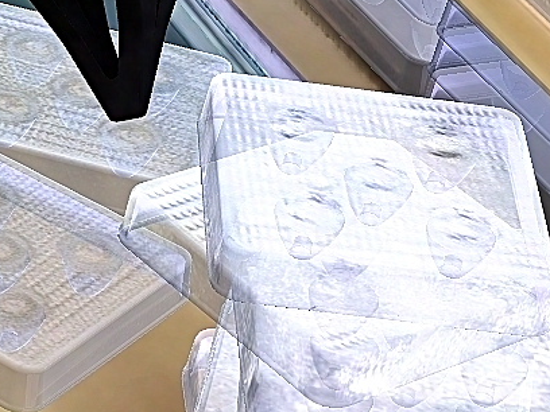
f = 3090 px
Along the camera's viewing axis, point column 277, row 46 is 123.3 cm out.
The scene depth at point column 86, row 72 is 108.8 cm.
In this photo, of point column 303, row 11 and point column 121, row 14, the one closer to the camera is point column 121, row 14.
The distance between the camera and point column 518, row 37 comes out to 112.7 cm.
